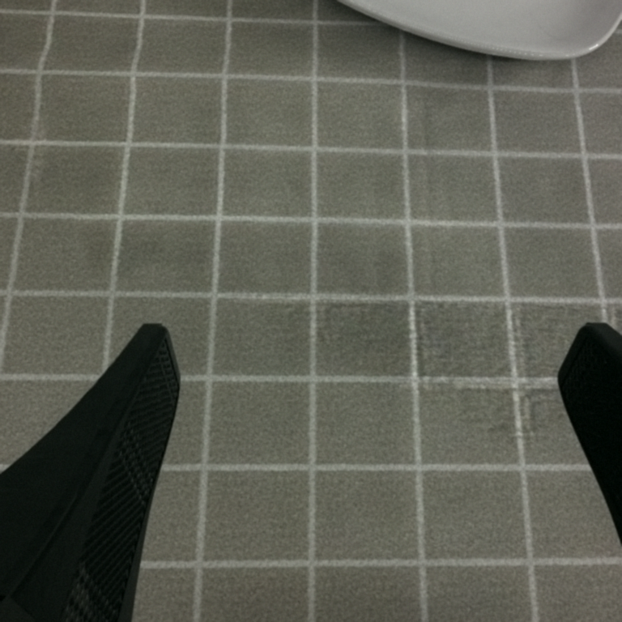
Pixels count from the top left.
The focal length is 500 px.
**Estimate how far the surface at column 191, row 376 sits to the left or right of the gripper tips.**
left by 7.0 cm

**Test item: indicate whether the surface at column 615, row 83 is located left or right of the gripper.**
right

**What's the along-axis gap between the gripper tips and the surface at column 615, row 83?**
approximately 19.8 cm

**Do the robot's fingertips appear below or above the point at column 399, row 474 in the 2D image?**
above

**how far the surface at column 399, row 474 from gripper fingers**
approximately 11.6 cm

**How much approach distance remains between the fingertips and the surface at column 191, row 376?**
approximately 6.2 cm

